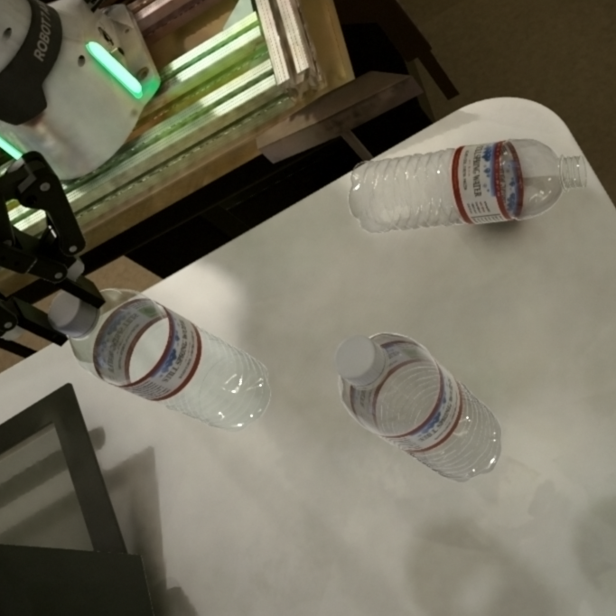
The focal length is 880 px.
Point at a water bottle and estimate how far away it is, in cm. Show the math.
Location: (154, 333)
Endpoints: (150, 400), (195, 324)
Apparent size = √((195 - 150)² + (400 - 324)²) = 88 px
Real size ≈ 6.0 cm
Distance = focal length · real size / apparent size = 880 · 6.0 / 88 = 60.0 cm
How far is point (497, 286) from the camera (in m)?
0.703
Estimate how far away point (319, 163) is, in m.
1.552
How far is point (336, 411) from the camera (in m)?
0.721
